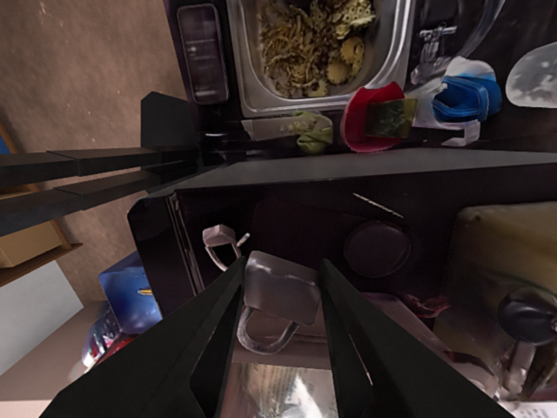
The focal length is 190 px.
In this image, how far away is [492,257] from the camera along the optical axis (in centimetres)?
16.4

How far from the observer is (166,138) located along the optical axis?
3.522ft

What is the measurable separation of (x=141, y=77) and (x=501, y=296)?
1746 mm

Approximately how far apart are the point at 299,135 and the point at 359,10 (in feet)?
1.043

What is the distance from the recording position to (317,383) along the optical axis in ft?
0.584

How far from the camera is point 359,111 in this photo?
0.424 metres

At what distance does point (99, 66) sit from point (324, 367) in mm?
1867

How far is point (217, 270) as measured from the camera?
239mm

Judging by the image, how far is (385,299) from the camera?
8.69 inches

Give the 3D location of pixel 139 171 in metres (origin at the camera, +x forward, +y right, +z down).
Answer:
(0.752, -0.562, -0.150)

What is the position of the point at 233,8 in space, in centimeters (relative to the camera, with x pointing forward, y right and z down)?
(37.1, -9.0, -40.1)

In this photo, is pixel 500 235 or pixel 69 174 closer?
pixel 500 235

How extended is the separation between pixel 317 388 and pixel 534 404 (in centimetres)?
15.4

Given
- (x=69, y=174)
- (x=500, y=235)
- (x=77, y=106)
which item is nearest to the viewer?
(x=500, y=235)

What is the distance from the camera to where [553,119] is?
0.292 m

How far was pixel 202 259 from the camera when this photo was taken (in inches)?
9.23

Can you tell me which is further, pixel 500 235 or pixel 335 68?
pixel 335 68
